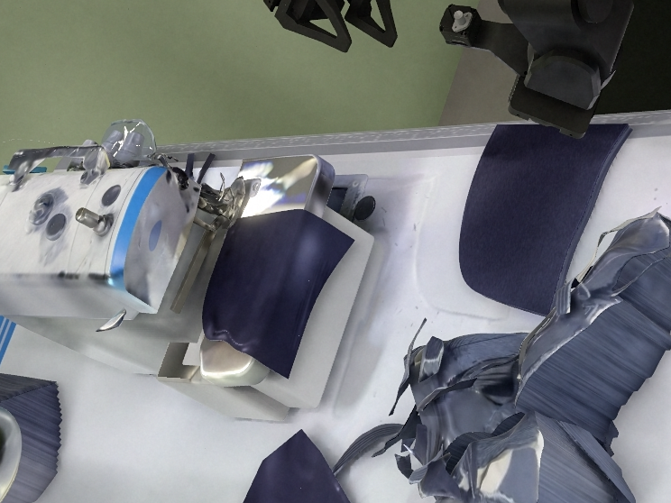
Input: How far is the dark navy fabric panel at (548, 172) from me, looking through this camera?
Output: approx. 1.75 m
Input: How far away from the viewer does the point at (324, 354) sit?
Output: approx. 1.83 m
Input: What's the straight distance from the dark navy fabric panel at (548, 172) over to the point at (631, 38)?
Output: approx. 0.82 m
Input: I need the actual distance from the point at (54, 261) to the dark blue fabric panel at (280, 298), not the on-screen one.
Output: approx. 0.20 m
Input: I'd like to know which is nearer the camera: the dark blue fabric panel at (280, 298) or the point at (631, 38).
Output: the dark blue fabric panel at (280, 298)
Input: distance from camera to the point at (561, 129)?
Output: approx. 1.62 m
